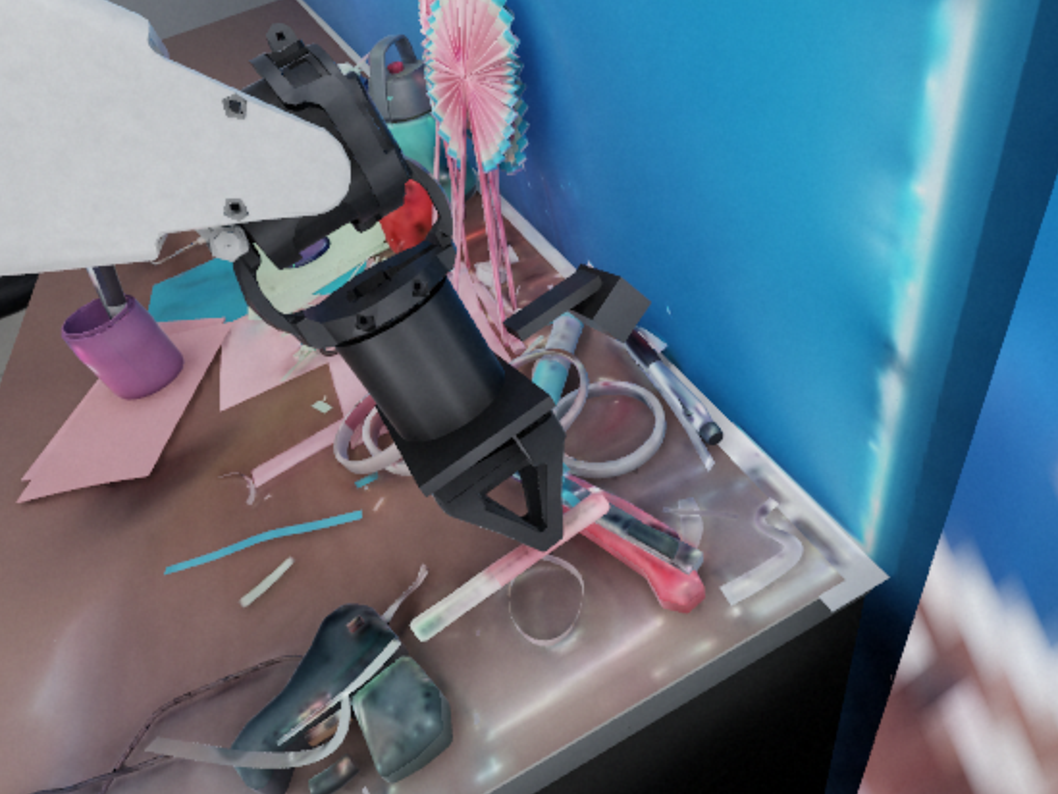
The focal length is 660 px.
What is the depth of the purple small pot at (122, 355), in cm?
60.3
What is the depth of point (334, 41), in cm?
159.2
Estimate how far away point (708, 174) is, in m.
0.35
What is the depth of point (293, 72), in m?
0.23
